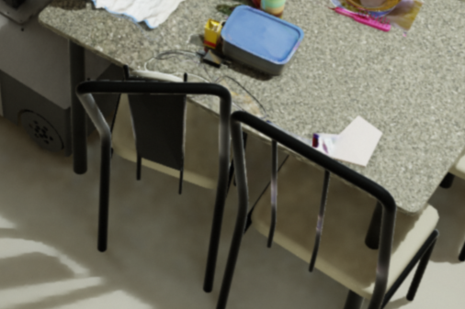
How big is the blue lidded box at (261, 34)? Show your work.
Real size ≈ 21.1 cm
Opposite edges: (228, 20), (296, 49)
Apparent size = sqrt((296 - 228)^2 + (49 - 20)^2) = 74 px
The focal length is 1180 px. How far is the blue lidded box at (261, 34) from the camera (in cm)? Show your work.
Distance = focal length * real size / apparent size = 1180 * 21.1 / 74 = 336.5 cm
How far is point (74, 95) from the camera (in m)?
3.651
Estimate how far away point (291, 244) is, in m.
3.275
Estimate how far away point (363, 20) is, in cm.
341.6
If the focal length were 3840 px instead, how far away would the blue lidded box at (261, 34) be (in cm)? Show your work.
Distance = focal length * real size / apparent size = 3840 * 21.1 / 74 = 1094.9 cm
